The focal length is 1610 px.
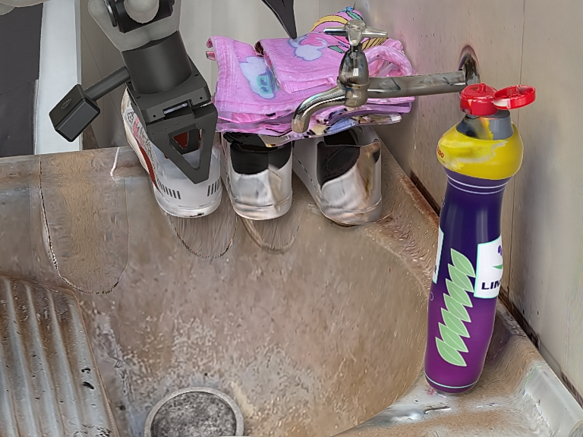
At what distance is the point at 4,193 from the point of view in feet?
5.175

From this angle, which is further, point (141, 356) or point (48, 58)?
point (48, 58)

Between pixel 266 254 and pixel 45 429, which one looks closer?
pixel 45 429

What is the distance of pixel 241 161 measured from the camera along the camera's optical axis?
1.528 metres

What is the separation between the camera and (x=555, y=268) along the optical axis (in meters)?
1.249

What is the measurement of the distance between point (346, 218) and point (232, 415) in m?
0.223

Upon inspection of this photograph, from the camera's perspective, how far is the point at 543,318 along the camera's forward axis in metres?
1.284

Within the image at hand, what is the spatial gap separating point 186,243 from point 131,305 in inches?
3.28

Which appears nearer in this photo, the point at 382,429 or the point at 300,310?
the point at 382,429

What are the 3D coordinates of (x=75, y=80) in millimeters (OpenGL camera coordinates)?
(-364, 234, -2724)

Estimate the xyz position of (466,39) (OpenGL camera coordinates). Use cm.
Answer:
(15.0, 15.3, -138.2)

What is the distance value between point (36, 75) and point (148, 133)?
126.5 centimetres

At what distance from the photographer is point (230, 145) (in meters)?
1.542

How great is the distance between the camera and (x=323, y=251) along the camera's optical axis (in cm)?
157.1

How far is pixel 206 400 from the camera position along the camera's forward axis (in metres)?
1.578

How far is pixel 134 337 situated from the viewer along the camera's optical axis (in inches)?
63.94

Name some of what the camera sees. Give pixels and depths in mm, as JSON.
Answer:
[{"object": "purple cleaner bottle", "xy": [462, 320], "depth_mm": 1246}, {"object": "silver tap handle", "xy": [357, 30], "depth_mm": 1328}]
